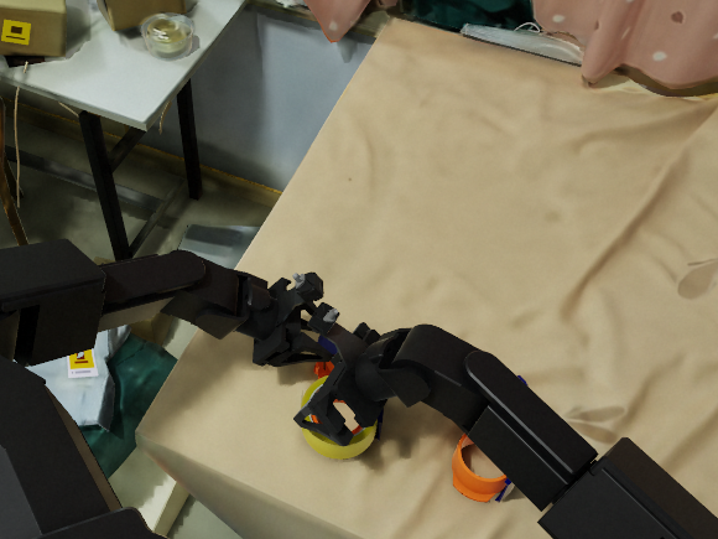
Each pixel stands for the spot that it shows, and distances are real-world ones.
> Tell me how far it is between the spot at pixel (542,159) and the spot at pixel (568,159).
about 4.3 cm
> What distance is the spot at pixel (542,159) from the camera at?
about 130.9 cm
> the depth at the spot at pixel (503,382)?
about 80.0 cm
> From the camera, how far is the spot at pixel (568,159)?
about 131.3 cm
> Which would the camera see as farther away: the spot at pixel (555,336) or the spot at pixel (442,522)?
the spot at pixel (555,336)
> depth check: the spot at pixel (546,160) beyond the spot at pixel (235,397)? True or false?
true
